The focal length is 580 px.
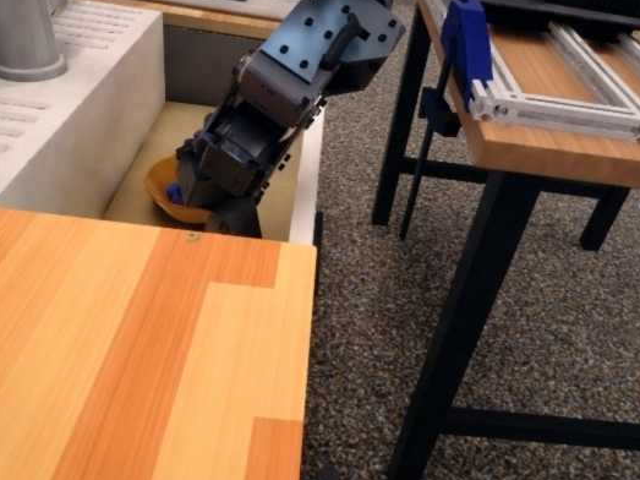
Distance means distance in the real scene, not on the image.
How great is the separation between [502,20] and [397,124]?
447 millimetres

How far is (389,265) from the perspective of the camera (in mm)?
1133

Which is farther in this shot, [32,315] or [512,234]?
[512,234]

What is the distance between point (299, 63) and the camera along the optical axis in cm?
28.3

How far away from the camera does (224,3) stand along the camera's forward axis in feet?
1.836

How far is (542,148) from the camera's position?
1.403 ft

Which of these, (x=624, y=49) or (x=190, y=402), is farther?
(x=624, y=49)

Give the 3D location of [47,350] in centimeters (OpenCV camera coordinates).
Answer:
(-10.4, 4.2, 22.8)

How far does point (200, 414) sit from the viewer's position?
0.213 m

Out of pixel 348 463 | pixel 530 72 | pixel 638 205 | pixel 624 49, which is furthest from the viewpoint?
pixel 638 205

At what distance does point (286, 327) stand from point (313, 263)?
0.148ft

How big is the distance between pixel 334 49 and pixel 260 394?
0.168 meters

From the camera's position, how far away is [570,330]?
41.27 inches

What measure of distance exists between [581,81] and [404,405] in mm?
534

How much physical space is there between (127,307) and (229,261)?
5.2cm

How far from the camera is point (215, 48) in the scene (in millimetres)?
564

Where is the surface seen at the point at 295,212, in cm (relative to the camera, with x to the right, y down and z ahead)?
(-1.4, -1.6, 34.1)

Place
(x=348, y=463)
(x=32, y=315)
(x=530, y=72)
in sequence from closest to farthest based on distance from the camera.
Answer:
(x=32, y=315) < (x=530, y=72) < (x=348, y=463)

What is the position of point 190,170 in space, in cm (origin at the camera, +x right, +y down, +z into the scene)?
(-7.6, -4.1, 34.5)

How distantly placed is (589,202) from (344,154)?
625mm

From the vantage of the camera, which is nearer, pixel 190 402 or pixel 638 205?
pixel 190 402

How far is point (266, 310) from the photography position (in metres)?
0.258

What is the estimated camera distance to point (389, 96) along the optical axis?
5.838 feet
